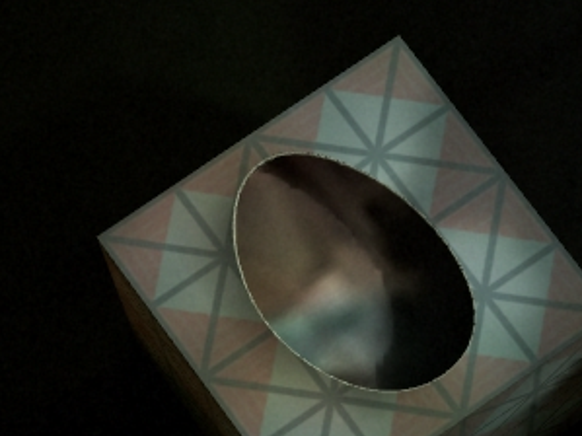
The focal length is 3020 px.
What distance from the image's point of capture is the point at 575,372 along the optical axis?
0.95 m

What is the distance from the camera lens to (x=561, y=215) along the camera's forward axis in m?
1.05

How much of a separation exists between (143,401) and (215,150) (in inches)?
3.67

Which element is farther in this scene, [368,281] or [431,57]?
[431,57]

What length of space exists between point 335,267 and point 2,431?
155 mm

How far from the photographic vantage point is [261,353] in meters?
0.91

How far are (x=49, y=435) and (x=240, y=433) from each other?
0.15 metres

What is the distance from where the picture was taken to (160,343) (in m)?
0.96

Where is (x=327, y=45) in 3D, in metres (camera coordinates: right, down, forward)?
(0.013, -0.061, 1.073)

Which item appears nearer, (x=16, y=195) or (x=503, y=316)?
(x=503, y=316)

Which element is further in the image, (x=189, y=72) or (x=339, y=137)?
(x=189, y=72)

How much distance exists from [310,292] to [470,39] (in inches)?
6.33

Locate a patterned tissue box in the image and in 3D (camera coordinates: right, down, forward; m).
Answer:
(458,349), at (0.052, 0.041, 0.942)

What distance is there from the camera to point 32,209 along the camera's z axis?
106.2 cm

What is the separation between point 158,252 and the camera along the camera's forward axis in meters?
0.92

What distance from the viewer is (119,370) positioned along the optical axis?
1.04 m

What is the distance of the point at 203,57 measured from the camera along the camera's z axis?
107.4cm

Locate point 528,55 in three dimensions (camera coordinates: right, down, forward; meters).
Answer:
(0.084, -0.058, 1.069)
